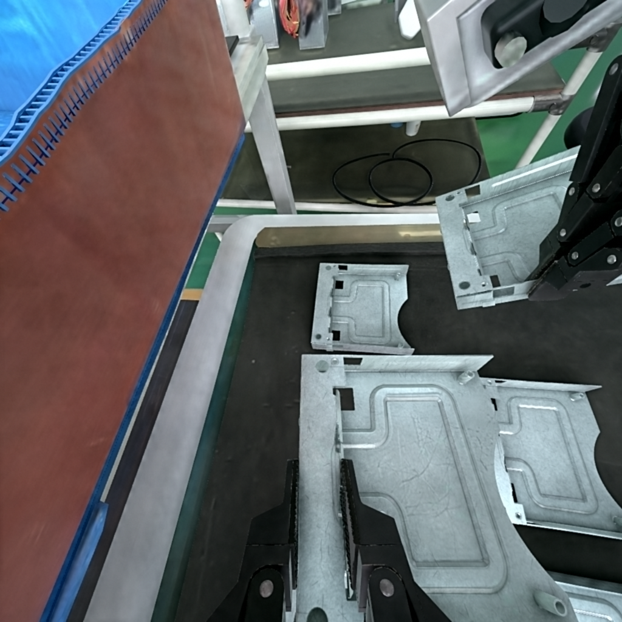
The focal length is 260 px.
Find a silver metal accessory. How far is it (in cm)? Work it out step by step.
Location: (360, 324)
Edge pixels: (314, 307), (399, 309)
Apparent span = sqrt((399 - 314)**2 + (309 - 307)**2) = 85 px
Physical span ~ 10.8 cm
Distance = focal length * physical span / apparent span = 260 * 10.8 / 85 = 33.0 cm
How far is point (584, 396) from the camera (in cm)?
24.3
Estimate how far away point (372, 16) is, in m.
0.95
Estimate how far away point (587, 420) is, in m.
0.24
